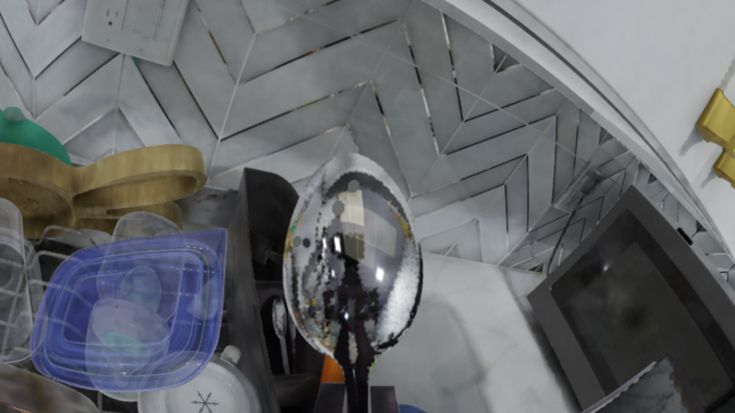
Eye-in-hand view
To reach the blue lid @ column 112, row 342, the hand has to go left.
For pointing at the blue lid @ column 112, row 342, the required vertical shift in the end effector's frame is down.
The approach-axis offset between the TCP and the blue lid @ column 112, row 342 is 7.1 cm.
